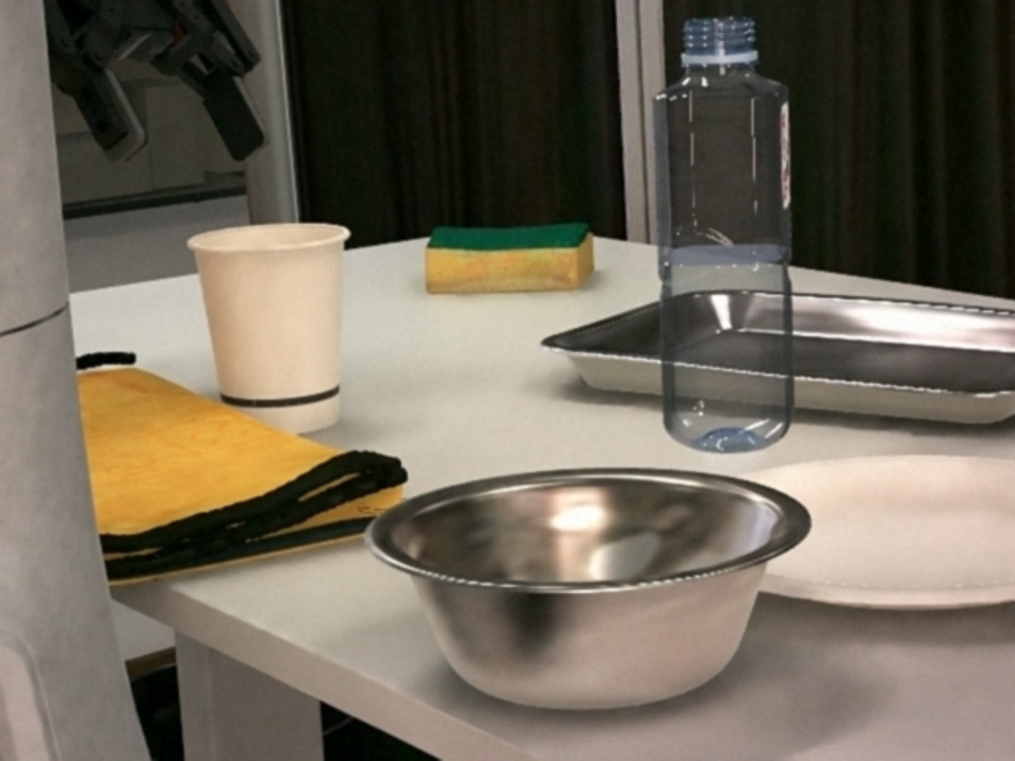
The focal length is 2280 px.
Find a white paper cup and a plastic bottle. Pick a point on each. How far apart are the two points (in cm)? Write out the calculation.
White paper cup: pixel (281, 324), depth ~ 102.4 cm
Plastic bottle: pixel (714, 183), depth ~ 93.4 cm
Gap across the image ~ 19.4 cm
Depth gap = 102.4 - 93.4 = 9.0 cm
Total distance = sqrt(gap across the image**2 + depth gap**2) = sqrt(19.4**2 + 9.0**2) = 21.4 cm
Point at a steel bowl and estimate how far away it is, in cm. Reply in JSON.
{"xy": [685, 576], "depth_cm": 64.2}
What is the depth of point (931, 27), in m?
1.42
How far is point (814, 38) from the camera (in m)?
1.50
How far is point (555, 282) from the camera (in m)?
1.36
